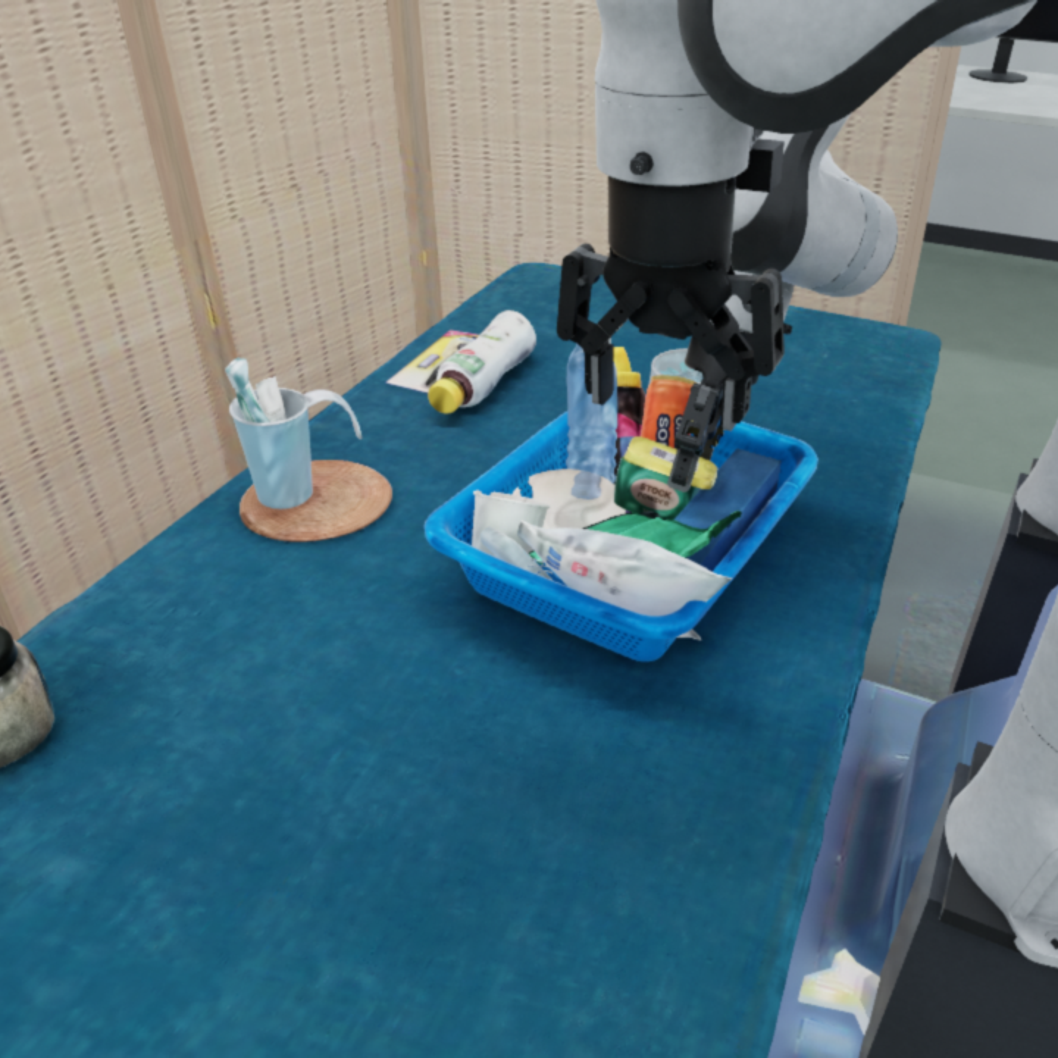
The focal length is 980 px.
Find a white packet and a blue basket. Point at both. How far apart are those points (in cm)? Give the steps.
White packet: at (661, 578), depth ≈ 79.4 cm
Blue basket: at (569, 610), depth ≈ 86.9 cm
Difference across the image ≈ 8.3 cm
Depth difference = 86.9 − 79.4 = 7.5 cm
Distance = √(difference across the image² + depth difference²) = √(8.3² + 7.5²) = 11.2 cm
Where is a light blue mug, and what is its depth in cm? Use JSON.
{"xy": [291, 465], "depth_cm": 101.9}
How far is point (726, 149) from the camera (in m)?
0.53
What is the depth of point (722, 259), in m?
0.58
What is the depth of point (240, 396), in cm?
96.9
